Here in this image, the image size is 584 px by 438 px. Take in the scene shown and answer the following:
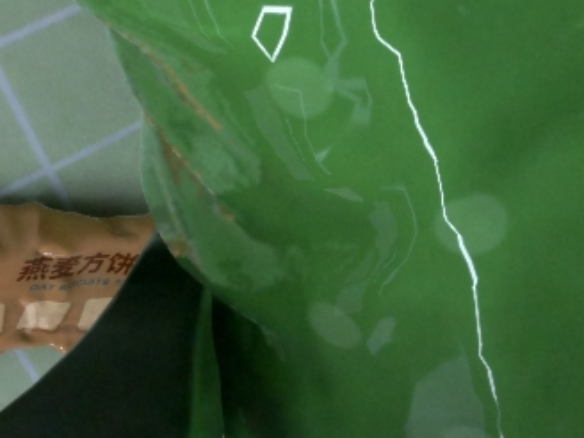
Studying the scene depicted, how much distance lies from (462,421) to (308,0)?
31 mm

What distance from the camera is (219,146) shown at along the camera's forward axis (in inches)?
2.46

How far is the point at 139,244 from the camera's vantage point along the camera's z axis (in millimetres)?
341

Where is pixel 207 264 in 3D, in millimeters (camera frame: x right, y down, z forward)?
(-6, 3, 75)

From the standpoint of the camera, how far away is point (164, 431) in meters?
0.070

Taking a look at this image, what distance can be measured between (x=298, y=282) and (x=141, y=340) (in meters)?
0.024

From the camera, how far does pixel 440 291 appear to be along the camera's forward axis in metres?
0.060

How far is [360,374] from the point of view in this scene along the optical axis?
68 mm

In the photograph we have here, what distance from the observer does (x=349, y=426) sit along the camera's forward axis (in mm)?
74

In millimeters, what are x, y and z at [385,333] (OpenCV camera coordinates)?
(6, 7, 64)

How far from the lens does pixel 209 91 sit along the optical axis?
0.058 m

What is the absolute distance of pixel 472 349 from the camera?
6.2 centimetres

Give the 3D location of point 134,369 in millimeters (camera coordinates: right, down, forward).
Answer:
(-12, 12, 80)

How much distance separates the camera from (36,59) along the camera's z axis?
0.304 meters
